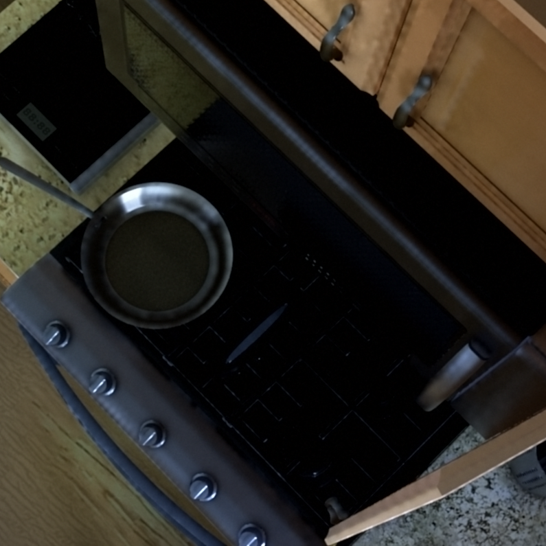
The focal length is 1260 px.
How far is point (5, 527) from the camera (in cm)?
311.3
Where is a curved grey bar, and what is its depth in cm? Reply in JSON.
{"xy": [189, 520], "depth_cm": 228.2}
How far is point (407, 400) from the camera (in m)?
2.286
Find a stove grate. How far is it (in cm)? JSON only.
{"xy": [260, 289], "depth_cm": 229.0}
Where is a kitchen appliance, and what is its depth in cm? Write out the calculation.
Location: (268, 152)
Endpoints: (97, 12), (480, 376)
Size in the image = √((480 − 97)² + (376 − 12)²) = 528 px
True size ≈ 68.9 cm
Depth = focal length × true size / size in the image = 1260 × 68.9 / 528 = 164.4 cm
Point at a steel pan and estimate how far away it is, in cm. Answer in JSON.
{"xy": [130, 252], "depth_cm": 230.3}
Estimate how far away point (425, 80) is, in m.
1.232
